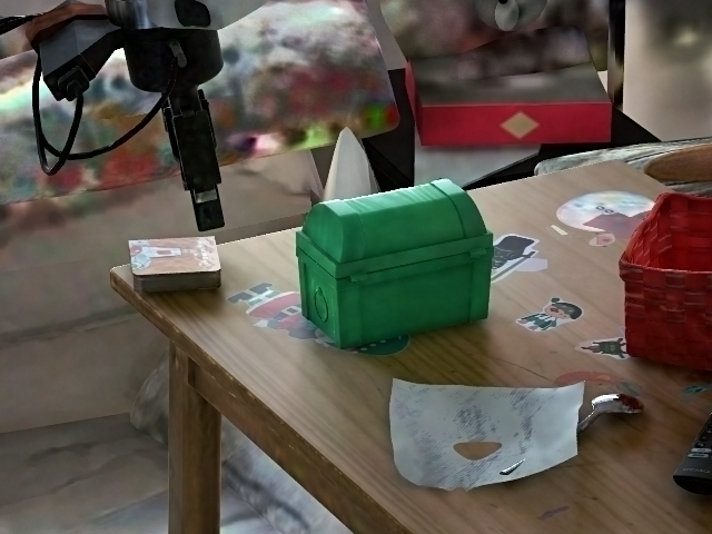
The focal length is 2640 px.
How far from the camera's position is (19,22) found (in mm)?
2096

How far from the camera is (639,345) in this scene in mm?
2010

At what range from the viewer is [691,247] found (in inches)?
82.38

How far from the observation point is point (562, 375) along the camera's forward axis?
6.534 feet

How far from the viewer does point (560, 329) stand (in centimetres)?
206.5

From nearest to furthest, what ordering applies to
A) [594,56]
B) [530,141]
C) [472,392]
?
1. [472,392]
2. [530,141]
3. [594,56]

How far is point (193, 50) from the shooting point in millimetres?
2032

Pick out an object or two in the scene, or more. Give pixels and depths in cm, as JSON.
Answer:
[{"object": "tiny board book", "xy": [179, 263], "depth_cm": 213.8}, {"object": "steel spoon", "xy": [604, 404], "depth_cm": 191.8}, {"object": "boxed plush toy", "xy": [555, 42], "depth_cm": 359.7}, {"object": "green plastic toy treasure chest", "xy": [415, 268], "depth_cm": 203.1}, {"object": "white paper", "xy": [417, 458], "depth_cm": 186.0}]

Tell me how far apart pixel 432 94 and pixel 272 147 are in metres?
0.355

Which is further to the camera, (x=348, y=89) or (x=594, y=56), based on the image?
(x=594, y=56)

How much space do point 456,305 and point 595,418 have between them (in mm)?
199

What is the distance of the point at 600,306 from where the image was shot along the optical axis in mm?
2104

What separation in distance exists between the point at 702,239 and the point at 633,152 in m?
1.166

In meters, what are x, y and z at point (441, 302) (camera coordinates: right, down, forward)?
(0.066, 0.027, 2.057)

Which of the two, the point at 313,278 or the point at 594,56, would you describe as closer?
the point at 313,278

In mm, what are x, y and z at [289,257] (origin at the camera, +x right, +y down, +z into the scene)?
(-55, -8, 2190)

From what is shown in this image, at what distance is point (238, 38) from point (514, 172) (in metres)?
0.422

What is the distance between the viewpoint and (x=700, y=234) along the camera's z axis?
6.847 ft
